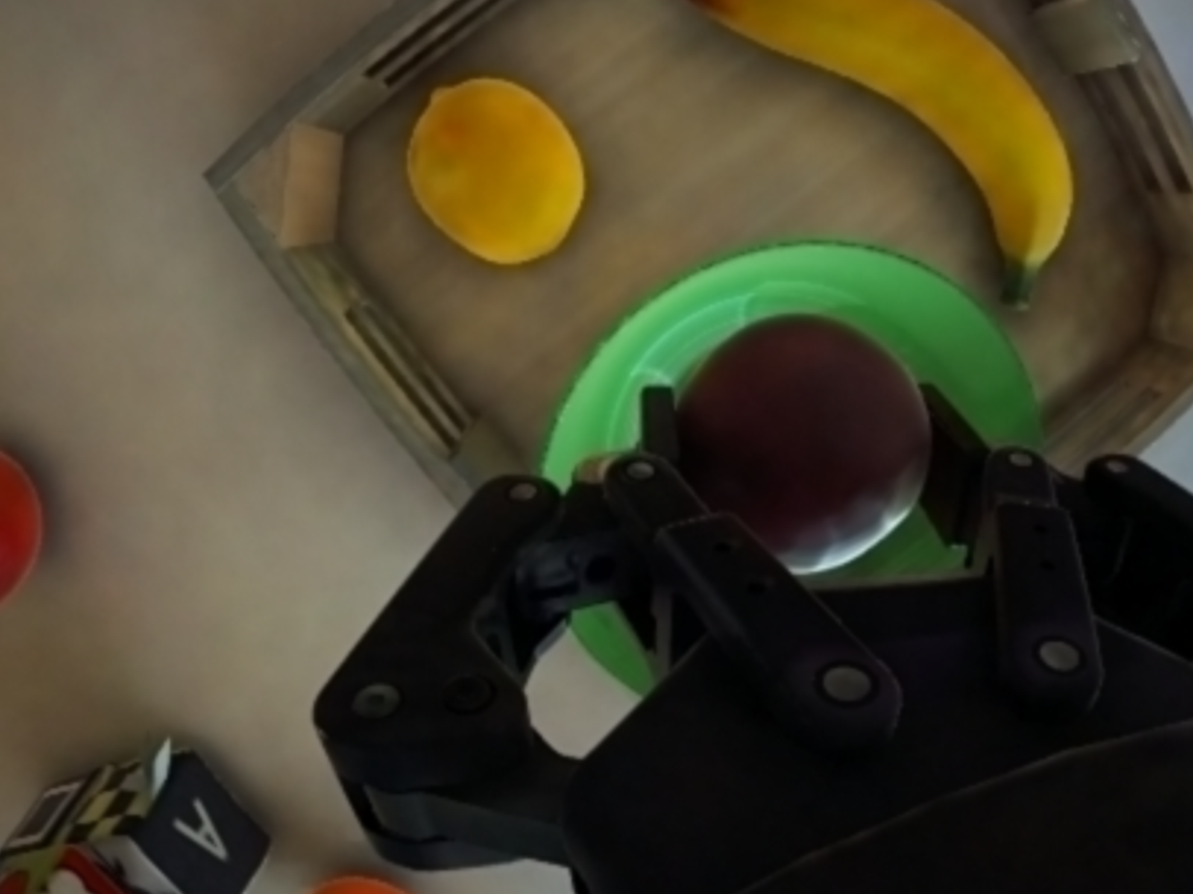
**Question:** Let's figure out how wide the yellow lemon is.
**Answer:** 0.057 meters

**Question:** Work out how far the yellow lemon near 485,142 is from the yellow banana near 854,39.
**Answer:** About 0.123 meters, straight-line.

